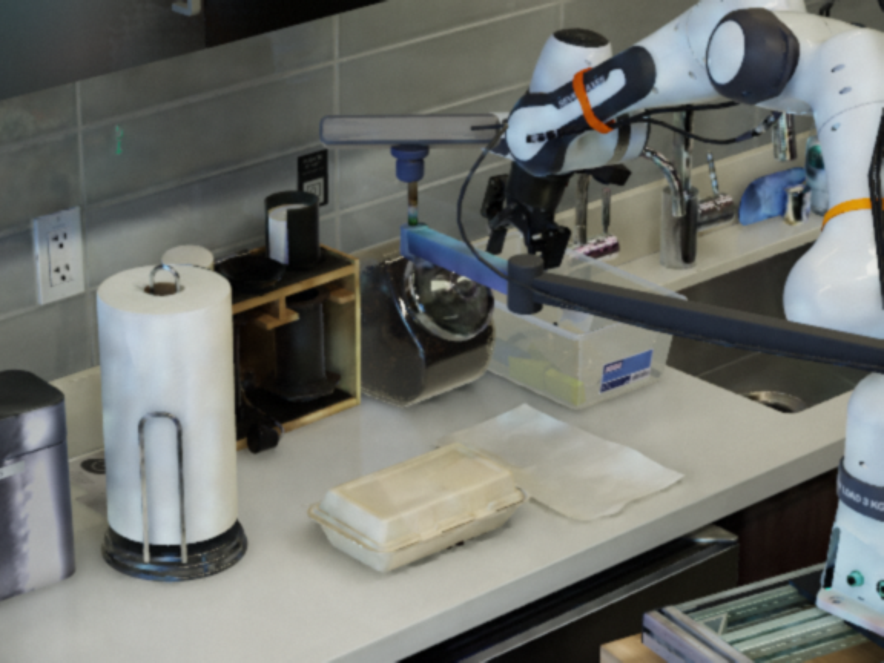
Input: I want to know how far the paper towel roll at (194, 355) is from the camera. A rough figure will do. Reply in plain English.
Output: The depth of the paper towel roll at (194, 355) is 3.0 m.
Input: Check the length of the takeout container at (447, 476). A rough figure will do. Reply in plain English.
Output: The span of the takeout container at (447, 476) along its longest direction is 0.2 m.
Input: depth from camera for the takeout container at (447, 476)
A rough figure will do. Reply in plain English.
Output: The takeout container at (447, 476) lies at roughly 3.2 m from the camera.
